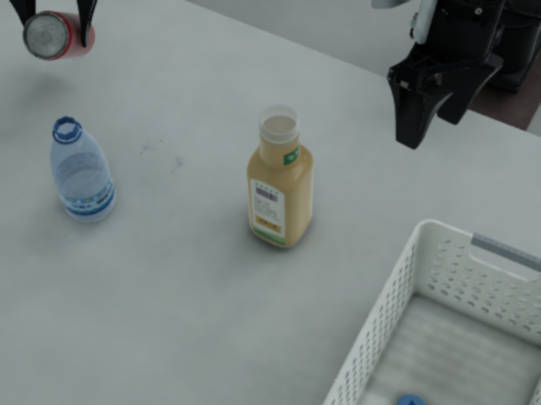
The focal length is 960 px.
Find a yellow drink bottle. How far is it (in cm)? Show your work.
Position in the image: (291, 205)
Edges: (248, 188), (312, 188)
Apparent span = 312 − 248 = 64 px
Real span ≈ 7.3 cm
Depth = focal length × real span / apparent span = 960 × 7.3 / 64 = 109.5 cm
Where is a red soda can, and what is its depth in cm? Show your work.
Position in the image: (46, 35)
Edges: (58, 11), (58, 60)
Apparent span = 60 − 11 = 49 px
Real span ≈ 5.5 cm
Depth = focal length × real span / apparent span = 960 × 5.5 / 49 = 107.8 cm
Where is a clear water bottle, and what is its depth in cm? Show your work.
Position in the image: (94, 185)
Edges: (53, 177), (106, 160)
Apparent span = √((106 − 53)² + (177 − 160)²) = 56 px
Real span ≈ 6.3 cm
Depth = focal length × real span / apparent span = 960 × 6.3 / 56 = 108.0 cm
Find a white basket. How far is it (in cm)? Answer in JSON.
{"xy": [408, 327], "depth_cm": 103.4}
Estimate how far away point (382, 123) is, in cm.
117.7
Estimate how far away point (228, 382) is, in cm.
102.6
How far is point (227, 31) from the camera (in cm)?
128.3
